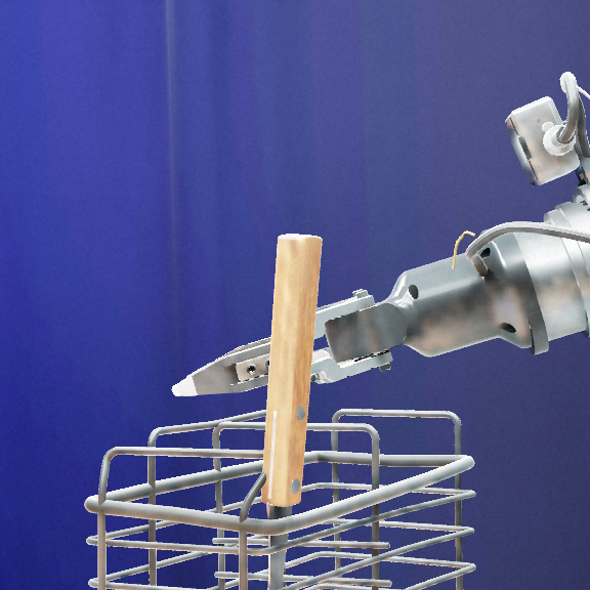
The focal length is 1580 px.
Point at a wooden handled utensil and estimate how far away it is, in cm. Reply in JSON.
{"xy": [288, 419], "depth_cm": 56.7}
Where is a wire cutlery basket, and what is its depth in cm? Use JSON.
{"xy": [111, 504], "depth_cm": 60.4}
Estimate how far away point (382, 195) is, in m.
1.68
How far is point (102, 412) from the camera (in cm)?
180.9
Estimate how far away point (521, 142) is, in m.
0.88
